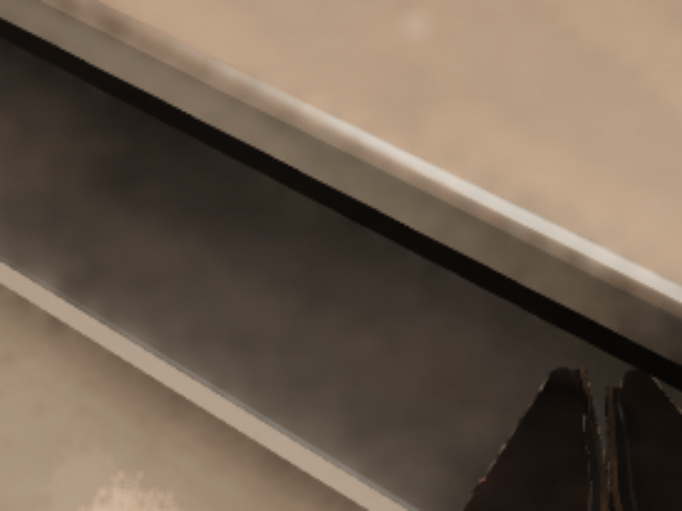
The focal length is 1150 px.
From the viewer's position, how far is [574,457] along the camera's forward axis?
71 millimetres

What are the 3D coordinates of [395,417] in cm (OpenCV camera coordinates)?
(0.5, 1.4, 10.1)

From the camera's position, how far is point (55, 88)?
0.437 feet

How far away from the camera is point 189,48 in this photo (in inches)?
2.85

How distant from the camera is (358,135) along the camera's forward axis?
0.216 feet

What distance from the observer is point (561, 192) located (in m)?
0.061

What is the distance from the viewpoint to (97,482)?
0.122m

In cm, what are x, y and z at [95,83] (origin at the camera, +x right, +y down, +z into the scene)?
(-1.6, -1.1, 8.1)

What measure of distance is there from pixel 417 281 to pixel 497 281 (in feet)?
0.147

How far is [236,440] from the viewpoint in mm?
122

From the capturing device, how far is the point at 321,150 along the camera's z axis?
0.223ft

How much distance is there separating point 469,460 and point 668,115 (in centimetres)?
4.2

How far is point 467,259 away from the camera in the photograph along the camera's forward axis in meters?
0.065

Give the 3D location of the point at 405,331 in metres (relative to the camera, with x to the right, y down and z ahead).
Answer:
(0.006, 0.007, 0.106)
